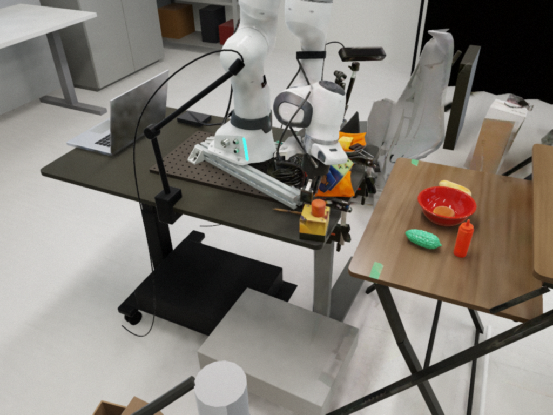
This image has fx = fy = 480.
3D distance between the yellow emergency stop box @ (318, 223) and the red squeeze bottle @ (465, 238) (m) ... 0.37
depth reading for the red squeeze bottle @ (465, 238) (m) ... 1.21
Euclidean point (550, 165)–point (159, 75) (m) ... 1.29
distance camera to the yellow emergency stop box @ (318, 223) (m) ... 1.23
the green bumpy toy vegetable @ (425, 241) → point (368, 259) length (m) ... 0.16
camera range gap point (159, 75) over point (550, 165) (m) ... 0.34
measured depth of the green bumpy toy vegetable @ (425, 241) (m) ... 1.25
